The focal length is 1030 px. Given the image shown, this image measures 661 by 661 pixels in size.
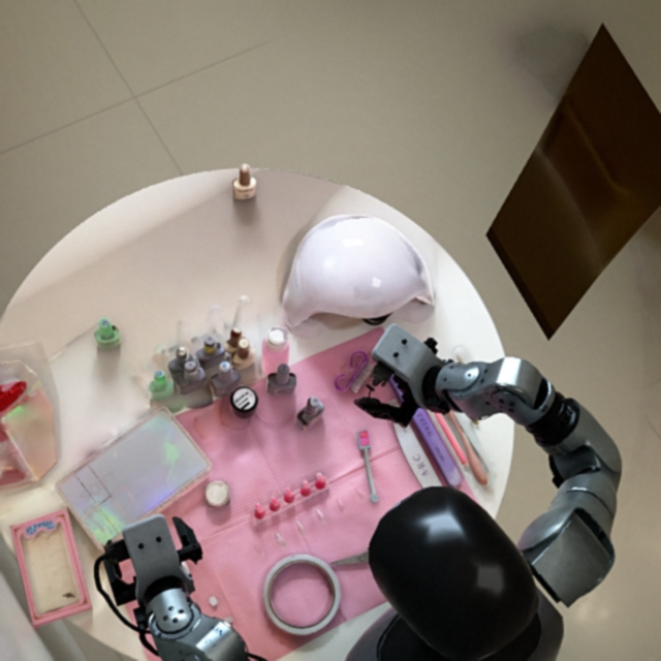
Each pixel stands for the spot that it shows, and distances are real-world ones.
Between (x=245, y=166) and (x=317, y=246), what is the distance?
0.521 ft

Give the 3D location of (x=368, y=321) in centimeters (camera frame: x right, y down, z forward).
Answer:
(5.2, -1.2, 142.3)

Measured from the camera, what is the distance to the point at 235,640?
1.061m

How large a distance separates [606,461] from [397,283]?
0.359m

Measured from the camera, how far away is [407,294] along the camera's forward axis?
137.2 centimetres

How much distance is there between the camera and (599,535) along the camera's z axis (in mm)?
1110

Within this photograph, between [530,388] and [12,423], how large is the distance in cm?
63.0

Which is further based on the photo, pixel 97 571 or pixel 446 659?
pixel 97 571

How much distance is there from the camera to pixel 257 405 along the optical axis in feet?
4.433

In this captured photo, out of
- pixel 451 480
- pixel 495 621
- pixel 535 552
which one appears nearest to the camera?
pixel 495 621

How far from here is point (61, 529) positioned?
126.7 centimetres

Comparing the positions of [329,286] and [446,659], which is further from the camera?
[329,286]

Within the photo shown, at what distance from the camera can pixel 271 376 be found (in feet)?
4.447

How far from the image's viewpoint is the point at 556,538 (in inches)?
40.02

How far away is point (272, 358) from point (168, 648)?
401 millimetres

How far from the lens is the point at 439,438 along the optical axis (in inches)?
54.01

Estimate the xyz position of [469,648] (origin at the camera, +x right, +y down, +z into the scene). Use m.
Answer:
(0.109, 0.249, 0.809)
